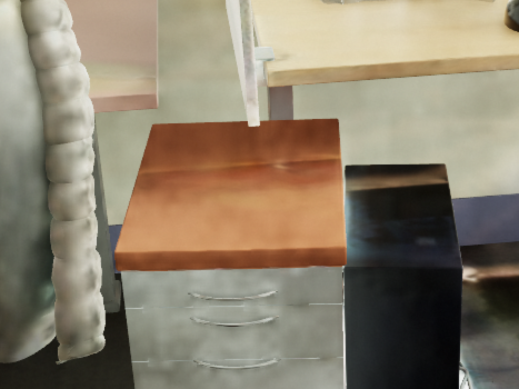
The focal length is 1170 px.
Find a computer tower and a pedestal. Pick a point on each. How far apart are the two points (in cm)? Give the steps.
Computer tower: pixel (401, 226), depth ≈ 225.5 cm
Pedestal: pixel (270, 353), depth ≈ 206.4 cm
Gap in the image plane ≈ 34.3 cm
Depth gap = 225.5 − 206.4 = 19.1 cm
Distance = √(gap in the image plane² + depth gap²) = √(34.3² + 19.1²) = 39.3 cm
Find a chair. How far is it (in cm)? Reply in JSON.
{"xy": [30, 221], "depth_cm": 169.0}
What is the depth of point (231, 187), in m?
2.174
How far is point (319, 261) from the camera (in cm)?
196.9
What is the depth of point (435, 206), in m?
2.322
